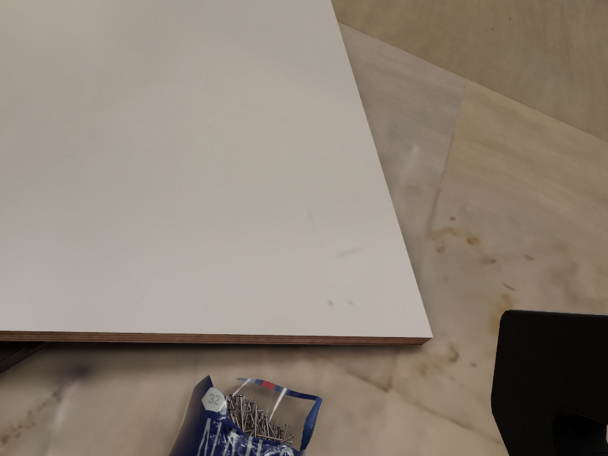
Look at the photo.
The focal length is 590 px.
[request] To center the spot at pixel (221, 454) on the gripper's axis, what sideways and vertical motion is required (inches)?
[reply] left: 0.1 in, down: 9.3 in
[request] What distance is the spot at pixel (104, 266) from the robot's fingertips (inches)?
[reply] roughly 17.0 in
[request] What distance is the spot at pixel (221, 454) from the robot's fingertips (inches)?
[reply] roughly 15.1 in
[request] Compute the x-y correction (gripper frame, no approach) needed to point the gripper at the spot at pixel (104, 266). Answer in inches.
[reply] left: 4.1 in, down: 4.9 in
